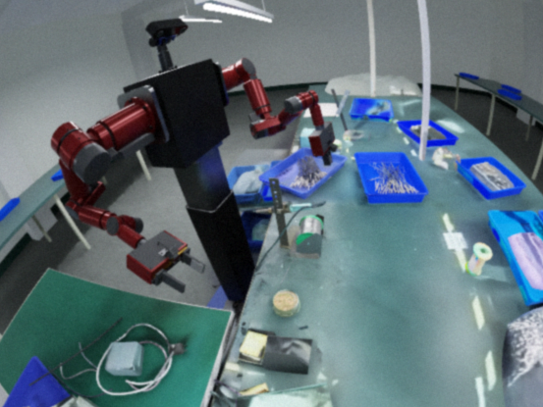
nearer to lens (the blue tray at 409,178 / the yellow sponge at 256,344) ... yellow sponge
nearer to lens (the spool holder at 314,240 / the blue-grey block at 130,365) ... blue-grey block
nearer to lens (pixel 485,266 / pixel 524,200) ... pixel 485,266
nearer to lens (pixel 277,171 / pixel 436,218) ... pixel 436,218
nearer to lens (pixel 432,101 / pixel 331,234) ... pixel 331,234
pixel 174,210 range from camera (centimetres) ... 249.6
